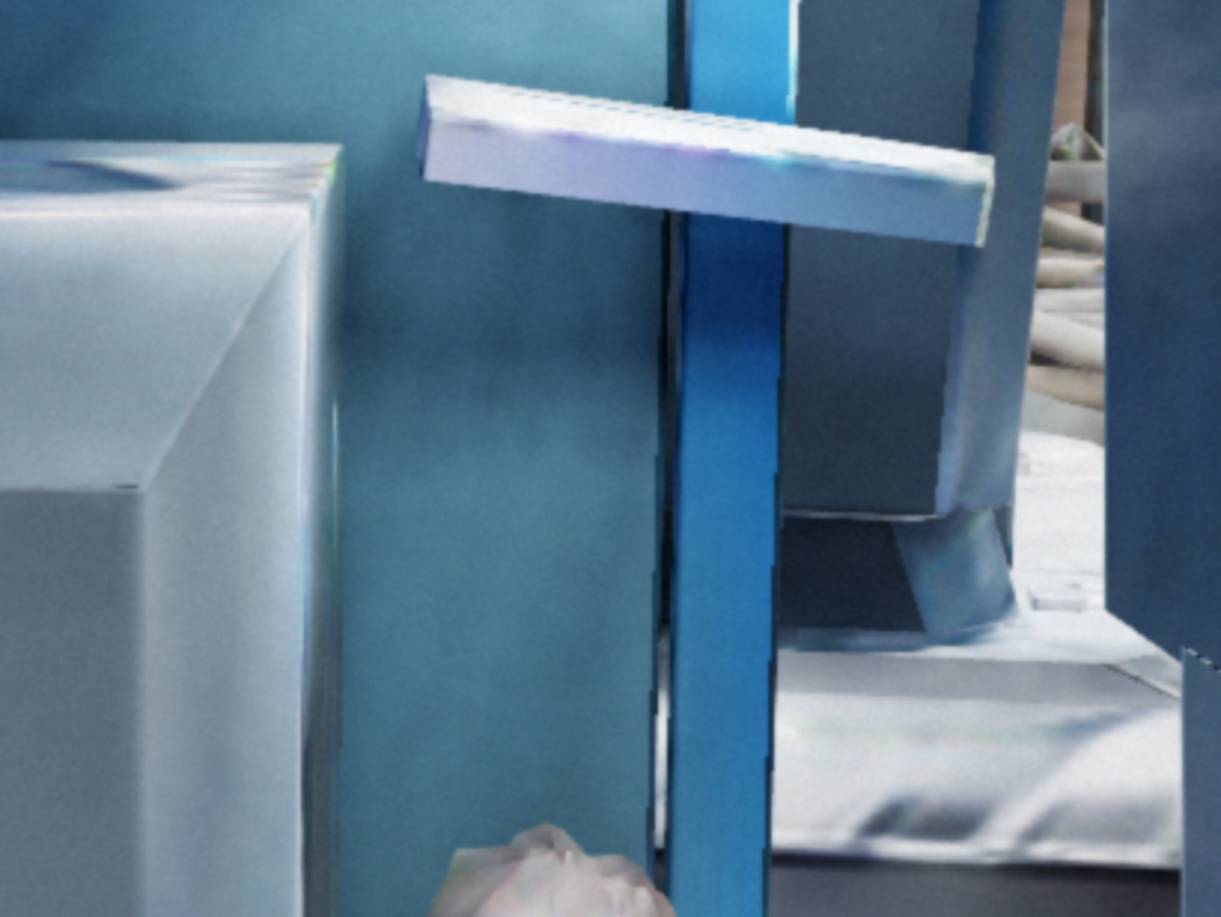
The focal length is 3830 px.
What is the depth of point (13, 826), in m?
0.524
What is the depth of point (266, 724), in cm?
71.7
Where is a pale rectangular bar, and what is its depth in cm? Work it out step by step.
Position in the image: (784, 180)
Endpoints: (416, 125), (991, 207)
Apparent span = sqrt((991 - 416)^2 + (207 - 125)^2) = 581 px
Actual span: about 13.0 cm
Depth = focal length * actual span / apparent span = 3830 * 13.0 / 581 = 85.7 cm
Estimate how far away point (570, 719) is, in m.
0.945
